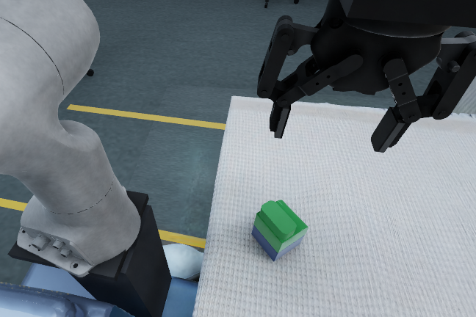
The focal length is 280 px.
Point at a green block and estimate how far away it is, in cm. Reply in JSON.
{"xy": [272, 224], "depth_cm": 43.9}
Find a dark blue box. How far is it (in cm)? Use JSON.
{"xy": [254, 230], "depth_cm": 50.4}
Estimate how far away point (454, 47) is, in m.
0.189
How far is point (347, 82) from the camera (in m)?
0.215
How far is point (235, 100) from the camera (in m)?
0.793
